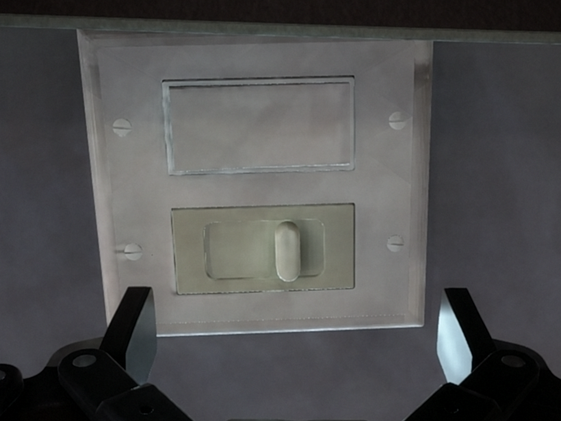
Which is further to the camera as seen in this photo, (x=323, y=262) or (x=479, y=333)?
(x=323, y=262)

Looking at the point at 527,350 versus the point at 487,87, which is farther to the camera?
the point at 487,87

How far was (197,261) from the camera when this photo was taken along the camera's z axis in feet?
0.874

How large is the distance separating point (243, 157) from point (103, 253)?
0.064m

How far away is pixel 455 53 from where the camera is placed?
0.253 meters

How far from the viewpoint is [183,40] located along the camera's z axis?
0.802ft

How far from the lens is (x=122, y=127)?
25.2 cm

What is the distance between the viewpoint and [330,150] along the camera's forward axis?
25.5cm

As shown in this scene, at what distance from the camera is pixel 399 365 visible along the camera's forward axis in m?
0.288

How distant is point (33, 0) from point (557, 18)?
5.56 inches

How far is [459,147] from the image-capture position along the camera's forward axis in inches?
10.36

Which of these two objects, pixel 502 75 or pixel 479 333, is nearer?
pixel 479 333

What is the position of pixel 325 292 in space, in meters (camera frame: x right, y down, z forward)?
(0.017, 0.031, 0.272)

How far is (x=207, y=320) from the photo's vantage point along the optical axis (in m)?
0.274

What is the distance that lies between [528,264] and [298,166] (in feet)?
0.325

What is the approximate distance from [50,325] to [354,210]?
12.5 centimetres

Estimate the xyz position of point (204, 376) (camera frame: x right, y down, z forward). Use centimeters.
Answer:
(-3.0, 6.6, 28.8)
